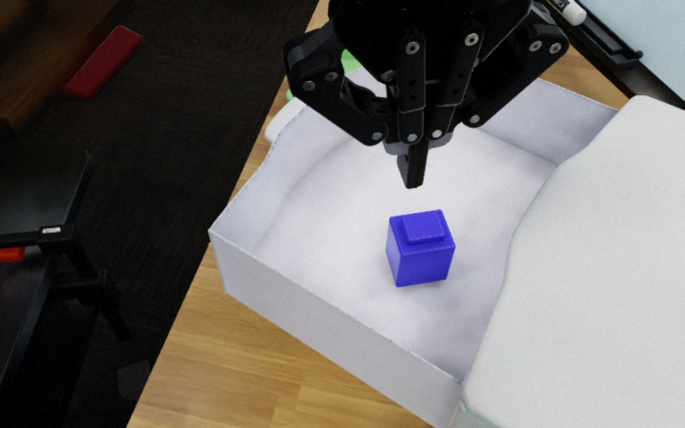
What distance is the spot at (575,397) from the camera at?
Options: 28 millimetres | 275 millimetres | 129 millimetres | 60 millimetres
275 millimetres
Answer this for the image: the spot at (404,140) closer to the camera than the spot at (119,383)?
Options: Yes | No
Yes
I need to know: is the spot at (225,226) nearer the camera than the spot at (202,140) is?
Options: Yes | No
Yes
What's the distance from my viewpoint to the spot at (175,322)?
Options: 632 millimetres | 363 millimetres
632 millimetres
